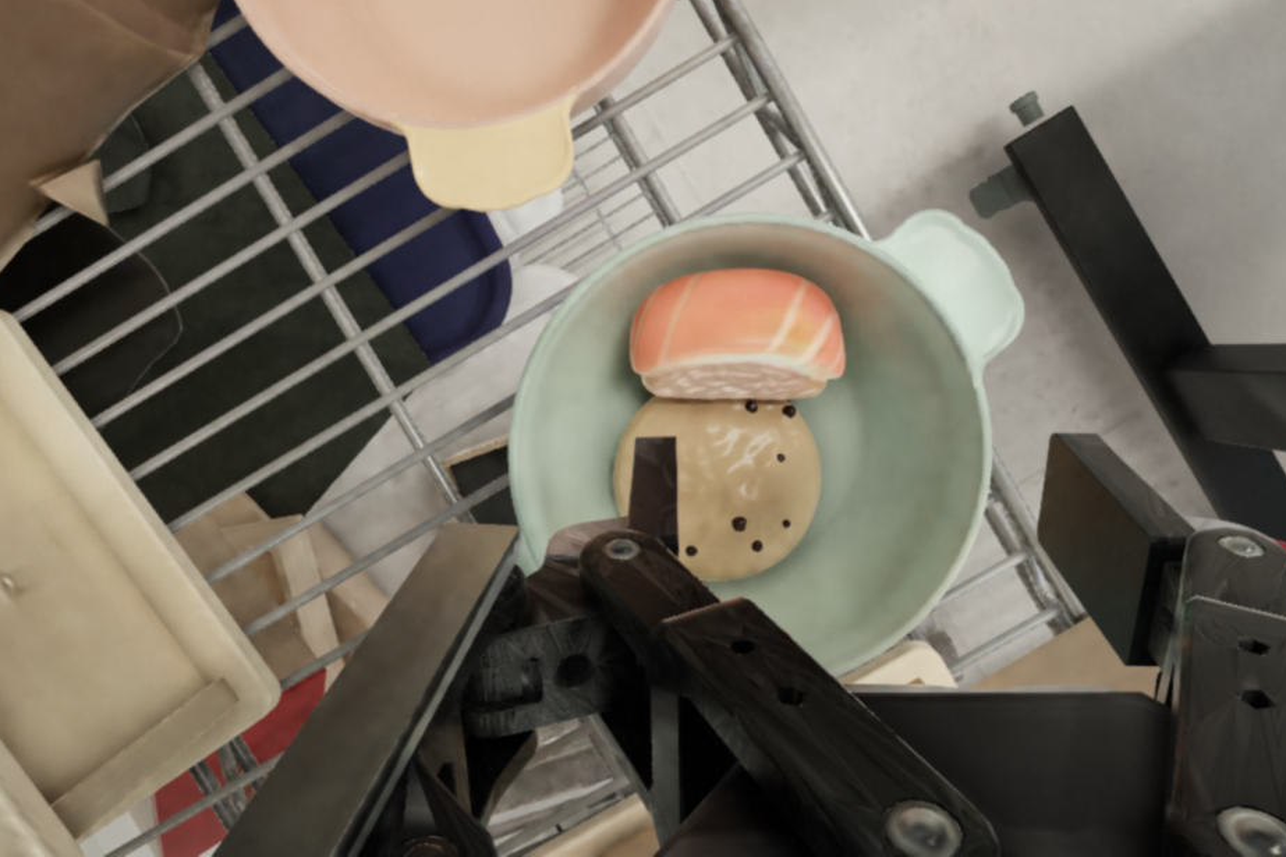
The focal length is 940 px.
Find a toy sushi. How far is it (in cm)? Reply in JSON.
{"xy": [707, 333], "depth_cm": 24.2}
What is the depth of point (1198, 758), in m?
0.080
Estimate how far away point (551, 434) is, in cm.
26.2
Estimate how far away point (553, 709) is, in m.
0.122
